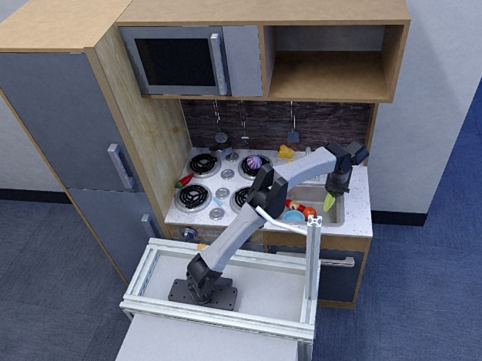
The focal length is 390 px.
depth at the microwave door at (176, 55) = 1013 mm
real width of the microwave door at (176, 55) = 269 mm
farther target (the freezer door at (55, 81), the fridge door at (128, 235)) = The fridge door
